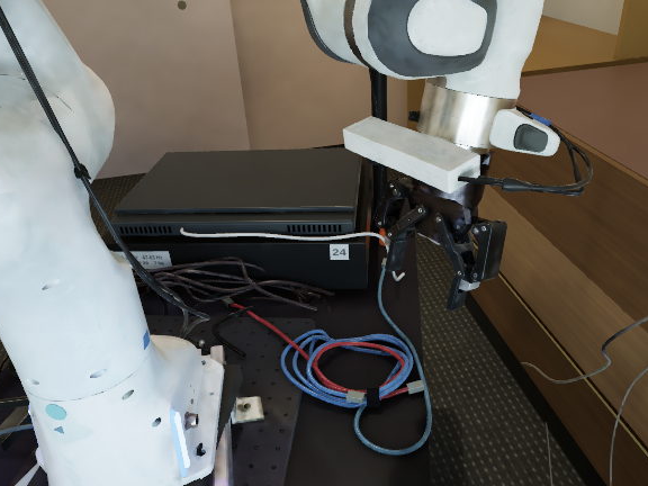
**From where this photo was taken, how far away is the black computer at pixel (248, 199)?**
92.0 cm

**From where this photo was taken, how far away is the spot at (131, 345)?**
47.0 cm

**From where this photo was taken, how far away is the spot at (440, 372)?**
173.7 cm

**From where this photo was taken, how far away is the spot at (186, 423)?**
55.7 cm

